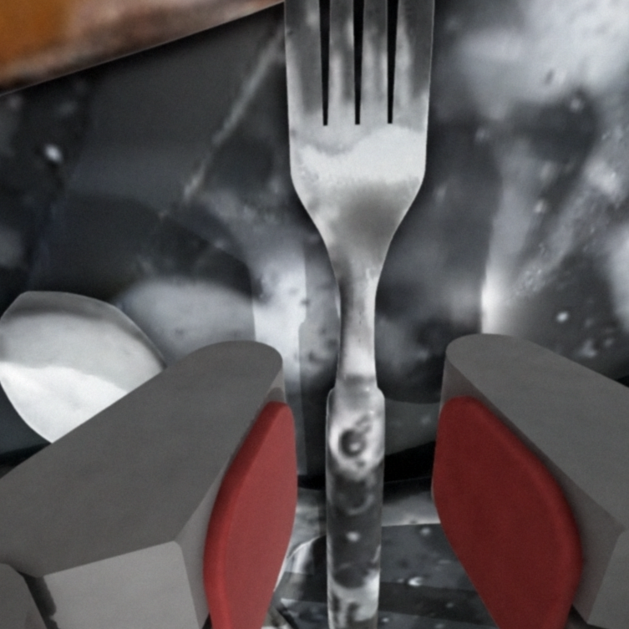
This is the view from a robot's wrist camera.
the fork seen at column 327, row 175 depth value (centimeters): 7.5
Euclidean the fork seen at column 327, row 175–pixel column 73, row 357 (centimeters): 7.4
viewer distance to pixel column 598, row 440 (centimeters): 5.6
